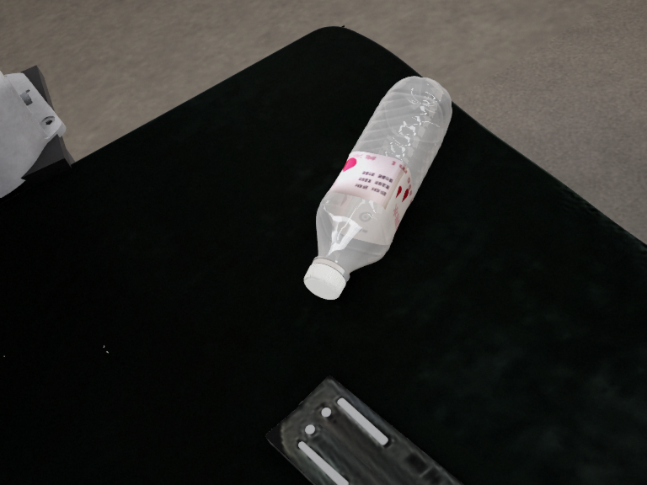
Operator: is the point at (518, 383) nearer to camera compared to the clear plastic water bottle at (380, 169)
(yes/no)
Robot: Yes
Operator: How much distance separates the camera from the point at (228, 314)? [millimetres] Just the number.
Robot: 565
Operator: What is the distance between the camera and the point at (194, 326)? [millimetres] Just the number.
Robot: 565
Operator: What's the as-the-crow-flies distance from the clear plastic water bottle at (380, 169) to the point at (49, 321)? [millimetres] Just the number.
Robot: 321
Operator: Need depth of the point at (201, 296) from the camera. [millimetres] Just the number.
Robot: 582
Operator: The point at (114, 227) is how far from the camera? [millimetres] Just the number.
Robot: 657
